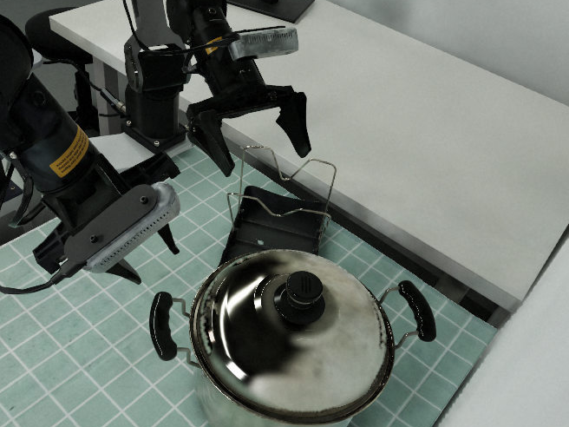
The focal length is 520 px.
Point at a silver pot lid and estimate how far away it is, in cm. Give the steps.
Position in the image: (291, 343)
Endpoints: (202, 291), (381, 380)
Apparent span = √((381 - 202)² + (380 - 291)²) = 200 px
Physical span ≈ 20.6 cm
Distance = focal length × physical span / apparent span = 520 × 20.6 / 200 = 53.6 cm
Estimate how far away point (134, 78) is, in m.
0.828
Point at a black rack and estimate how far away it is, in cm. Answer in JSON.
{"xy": [297, 231], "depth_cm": 84.3}
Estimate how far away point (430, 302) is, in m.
0.777
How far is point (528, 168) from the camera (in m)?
1.048
